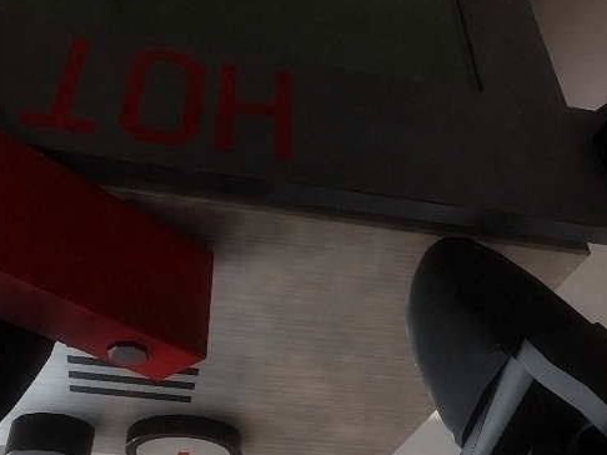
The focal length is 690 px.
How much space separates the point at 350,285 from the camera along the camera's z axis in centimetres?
13.1

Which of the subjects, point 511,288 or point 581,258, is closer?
point 511,288

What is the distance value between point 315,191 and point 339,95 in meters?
0.023

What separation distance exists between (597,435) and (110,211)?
2.88 inches

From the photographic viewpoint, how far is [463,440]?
10.0 centimetres

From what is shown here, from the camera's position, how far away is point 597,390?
0.269ft

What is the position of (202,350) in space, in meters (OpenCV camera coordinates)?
(-0.016, 0.019, 0.106)

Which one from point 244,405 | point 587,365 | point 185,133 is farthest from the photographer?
point 244,405

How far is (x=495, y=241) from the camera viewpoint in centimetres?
12.1

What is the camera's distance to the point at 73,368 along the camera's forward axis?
0.157m

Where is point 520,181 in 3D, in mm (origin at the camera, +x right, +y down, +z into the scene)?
(38, -8, 122)

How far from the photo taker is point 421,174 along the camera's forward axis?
0.385ft

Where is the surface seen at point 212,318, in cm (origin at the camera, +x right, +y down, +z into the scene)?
(-1.9, 1.9, 14.0)

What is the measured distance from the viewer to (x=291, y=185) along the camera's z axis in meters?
0.110

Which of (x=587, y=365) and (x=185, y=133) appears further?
(x=185, y=133)

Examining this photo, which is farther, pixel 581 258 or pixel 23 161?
pixel 581 258

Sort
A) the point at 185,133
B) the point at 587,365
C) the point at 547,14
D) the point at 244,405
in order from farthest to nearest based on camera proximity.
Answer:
the point at 547,14
the point at 244,405
the point at 185,133
the point at 587,365

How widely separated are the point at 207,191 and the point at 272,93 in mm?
22

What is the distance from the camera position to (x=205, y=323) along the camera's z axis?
0.109 metres

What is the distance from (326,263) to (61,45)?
0.060m

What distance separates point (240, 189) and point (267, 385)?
70 millimetres

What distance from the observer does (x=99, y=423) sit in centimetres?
18.3

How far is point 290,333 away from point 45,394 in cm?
6.9
